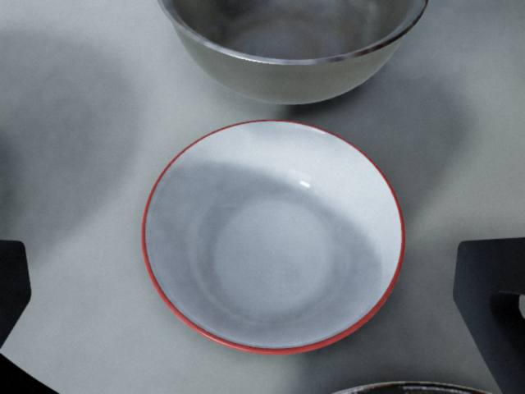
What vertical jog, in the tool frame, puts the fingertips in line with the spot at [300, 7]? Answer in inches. up by 3.6
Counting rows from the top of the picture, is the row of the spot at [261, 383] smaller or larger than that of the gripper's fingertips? larger
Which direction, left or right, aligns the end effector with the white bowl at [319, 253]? right
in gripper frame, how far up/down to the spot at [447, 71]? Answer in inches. up by 2.1
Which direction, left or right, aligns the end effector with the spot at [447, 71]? right
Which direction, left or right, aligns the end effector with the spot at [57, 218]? left
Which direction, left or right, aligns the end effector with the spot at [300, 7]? right
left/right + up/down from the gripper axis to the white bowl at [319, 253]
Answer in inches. right by 1.1; down by 0.8
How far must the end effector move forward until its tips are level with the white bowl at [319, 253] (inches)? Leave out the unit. 2.4
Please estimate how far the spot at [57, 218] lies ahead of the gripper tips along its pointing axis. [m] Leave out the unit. 0.076
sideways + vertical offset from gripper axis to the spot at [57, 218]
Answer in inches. left by 3.2; down by 0.4
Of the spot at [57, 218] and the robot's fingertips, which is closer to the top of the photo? the spot at [57, 218]
